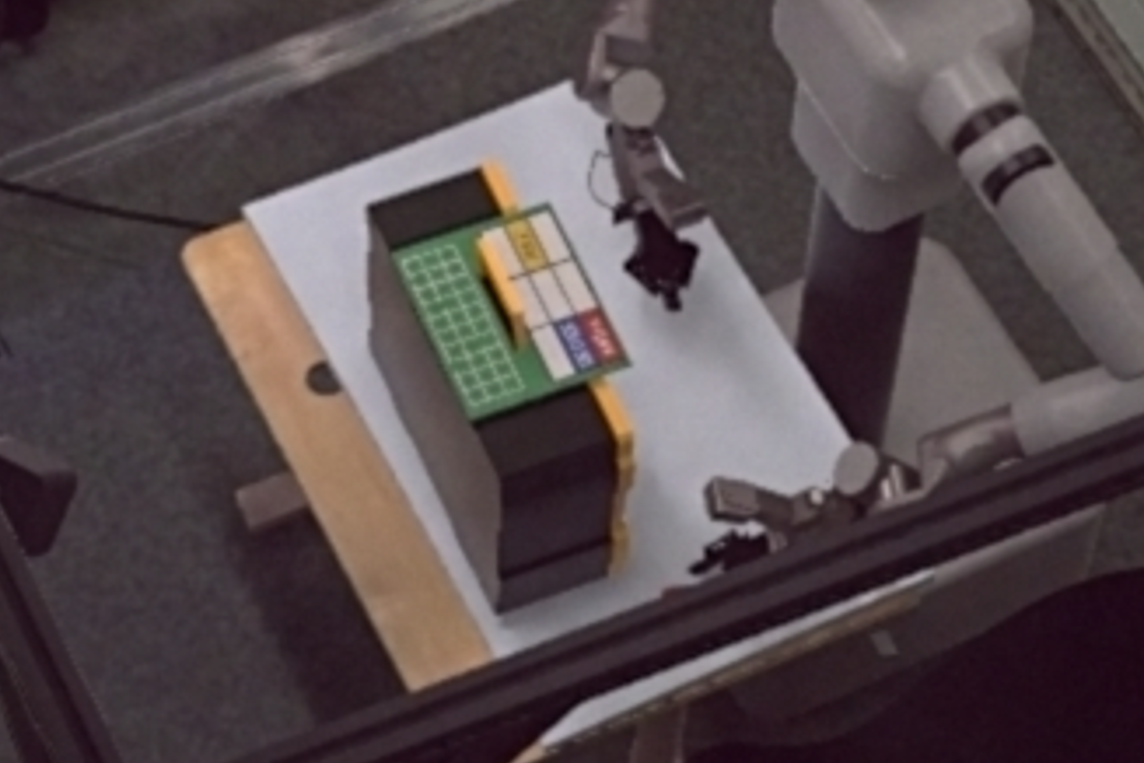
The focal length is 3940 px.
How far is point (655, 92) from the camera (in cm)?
449.6
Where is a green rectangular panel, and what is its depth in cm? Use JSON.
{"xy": [565, 299], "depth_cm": 430.8}
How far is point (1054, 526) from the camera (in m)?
4.944
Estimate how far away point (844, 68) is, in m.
4.240
